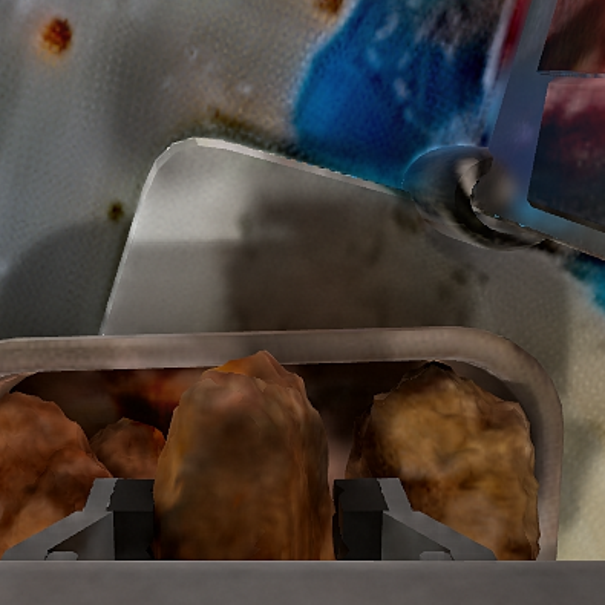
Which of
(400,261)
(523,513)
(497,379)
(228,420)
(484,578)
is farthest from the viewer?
(400,261)

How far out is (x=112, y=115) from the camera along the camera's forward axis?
0.856 feet

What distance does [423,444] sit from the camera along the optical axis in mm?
239

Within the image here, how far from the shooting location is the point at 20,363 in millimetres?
227

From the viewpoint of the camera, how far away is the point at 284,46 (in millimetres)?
267

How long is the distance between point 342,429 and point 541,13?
153mm

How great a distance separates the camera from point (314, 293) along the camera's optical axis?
0.911ft

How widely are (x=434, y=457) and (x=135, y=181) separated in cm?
13.1

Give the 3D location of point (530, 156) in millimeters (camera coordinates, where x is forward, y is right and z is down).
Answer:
(231, 65, -42)

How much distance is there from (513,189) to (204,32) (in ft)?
0.368

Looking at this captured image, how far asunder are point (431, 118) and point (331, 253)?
2.41 inches

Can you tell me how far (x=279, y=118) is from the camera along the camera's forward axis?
27.3 cm

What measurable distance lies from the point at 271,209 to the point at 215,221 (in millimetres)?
19

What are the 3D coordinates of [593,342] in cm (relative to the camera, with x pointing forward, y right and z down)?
(30.2, 10.5, 1.4)

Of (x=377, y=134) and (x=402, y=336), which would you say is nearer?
(x=402, y=336)

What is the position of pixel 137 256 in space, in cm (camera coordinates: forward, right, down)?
(26.3, -5.5, -1.5)

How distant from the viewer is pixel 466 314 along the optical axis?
0.290 m

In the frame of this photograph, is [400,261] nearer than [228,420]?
No

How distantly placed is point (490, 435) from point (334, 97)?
122 millimetres

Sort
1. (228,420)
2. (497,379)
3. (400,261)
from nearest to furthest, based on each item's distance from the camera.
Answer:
(228,420)
(497,379)
(400,261)

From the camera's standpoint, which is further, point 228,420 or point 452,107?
point 452,107

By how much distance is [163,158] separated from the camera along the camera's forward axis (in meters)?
0.257

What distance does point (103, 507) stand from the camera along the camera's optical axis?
16.7cm
